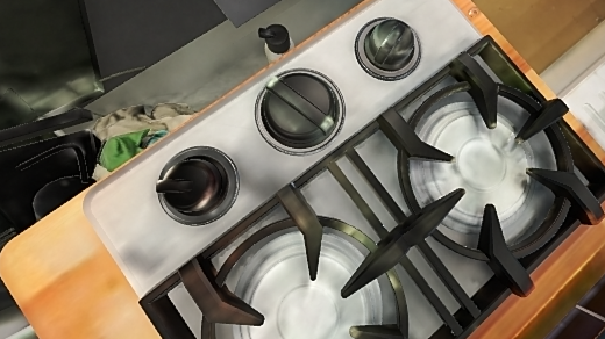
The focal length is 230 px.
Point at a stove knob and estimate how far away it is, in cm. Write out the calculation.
Position in the image: (393, 37)
Opposite edges: (364, 45), (413, 45)
Span in pixels = 413 − 364 = 49 px
Physical span ≈ 3.4 cm
Depth = focal length × physical span / span in pixels = 230 × 3.4 / 49 = 16.0 cm
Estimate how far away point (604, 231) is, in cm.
17.6
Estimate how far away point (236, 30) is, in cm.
76.1
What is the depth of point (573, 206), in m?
0.14
